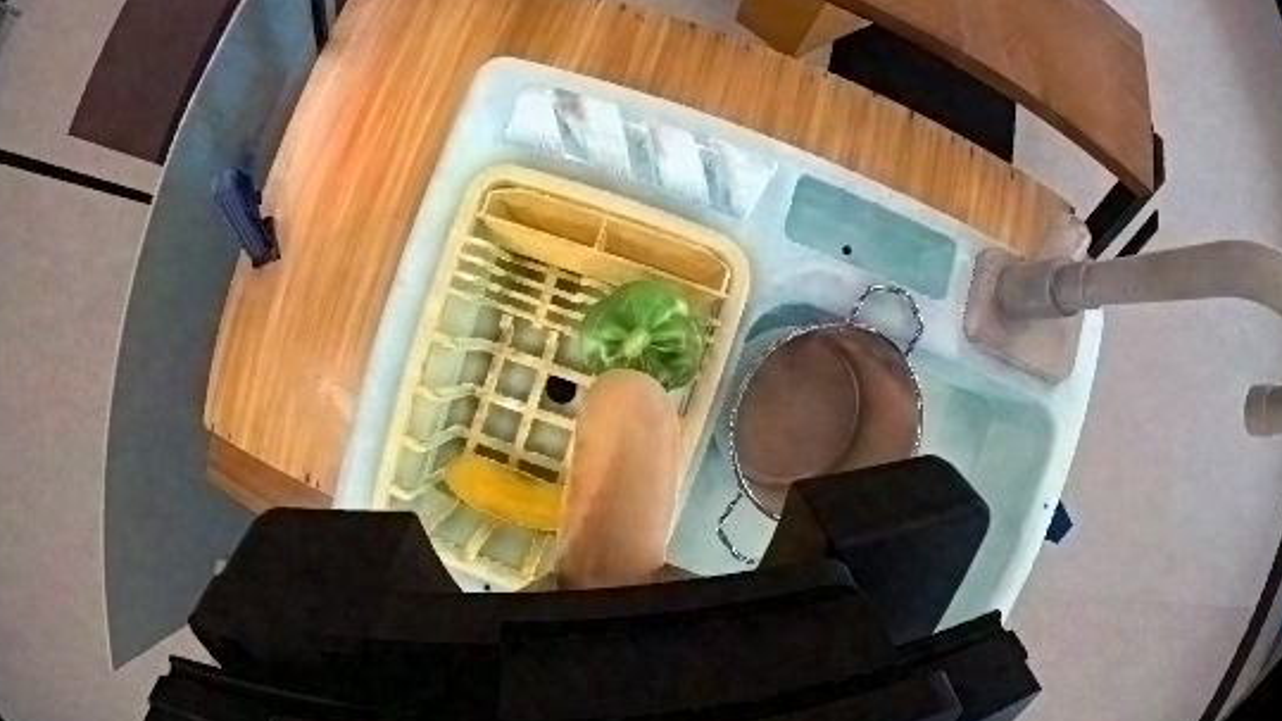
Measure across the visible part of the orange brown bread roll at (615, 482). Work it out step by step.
True span ≈ 3.1 cm
Edges: (568, 475), (677, 491)
Span in pixels = √((677 - 568)² + (491 - 475)²) = 110 px
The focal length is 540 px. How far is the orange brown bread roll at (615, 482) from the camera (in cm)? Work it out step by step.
Depth = focal length · true span / span in pixels = 540 · 3.1 / 110 = 15.2 cm
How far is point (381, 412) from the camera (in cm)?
23.8
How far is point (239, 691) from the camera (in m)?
0.034
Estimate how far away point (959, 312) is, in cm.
22.3
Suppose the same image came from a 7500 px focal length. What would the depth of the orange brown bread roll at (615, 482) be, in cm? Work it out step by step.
Depth = focal length · true span / span in pixels = 7500 · 3.1 / 110 = 211.4 cm
